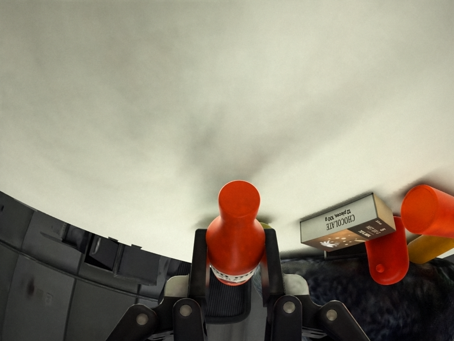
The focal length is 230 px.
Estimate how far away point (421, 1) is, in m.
0.05
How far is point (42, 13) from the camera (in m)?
0.06
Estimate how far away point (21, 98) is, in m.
0.10
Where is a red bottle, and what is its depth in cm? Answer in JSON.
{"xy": [237, 236], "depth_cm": 8.7}
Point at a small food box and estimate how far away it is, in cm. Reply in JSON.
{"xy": [345, 228], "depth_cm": 15.6}
